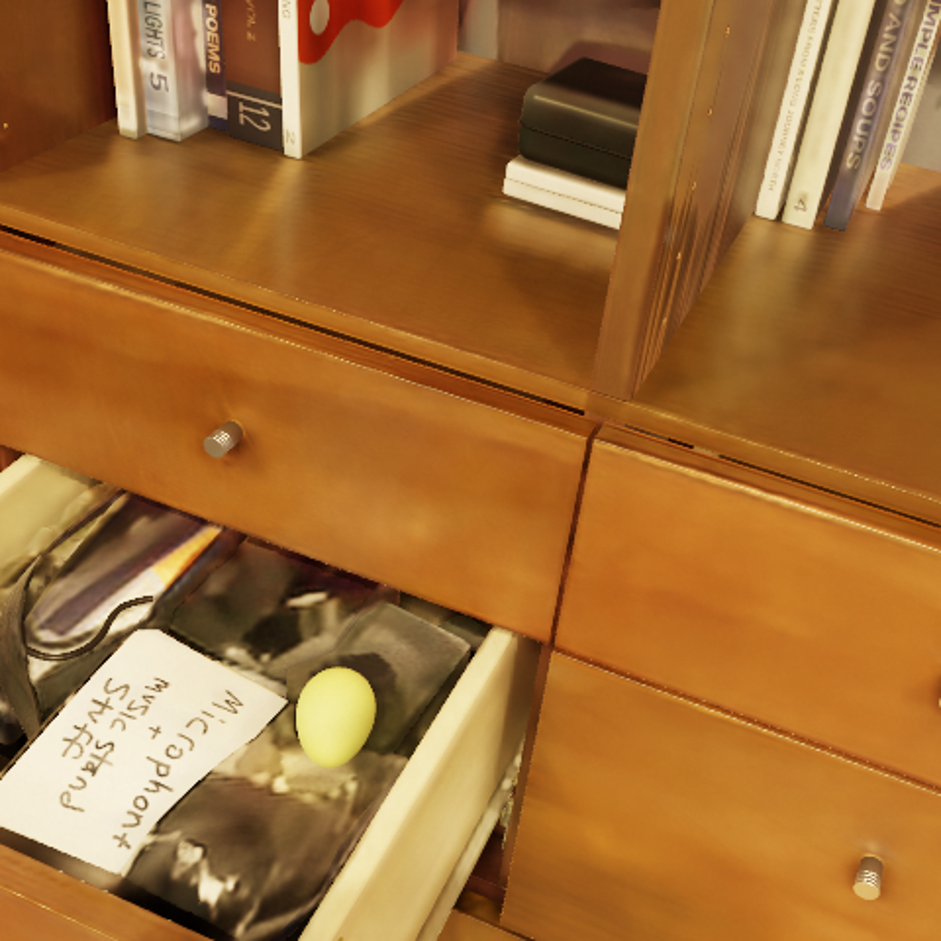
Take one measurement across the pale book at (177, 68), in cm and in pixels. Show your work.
Actual size: about 3.5 cm
Edge pixels: (143, 71), (205, 67)
Apparent size = sqrt((205 - 143)^2 + (71 - 67)^2) = 62 px
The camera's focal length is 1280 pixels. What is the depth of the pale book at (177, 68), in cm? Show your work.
Distance = focal length * actual size / apparent size = 1280 * 3.5 / 62 = 72.3 cm
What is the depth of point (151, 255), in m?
0.611
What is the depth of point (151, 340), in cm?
61.4
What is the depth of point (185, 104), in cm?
71.2
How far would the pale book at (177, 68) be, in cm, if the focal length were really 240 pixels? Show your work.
Distance = focal length * actual size / apparent size = 240 * 3.5 / 62 = 13.5 cm
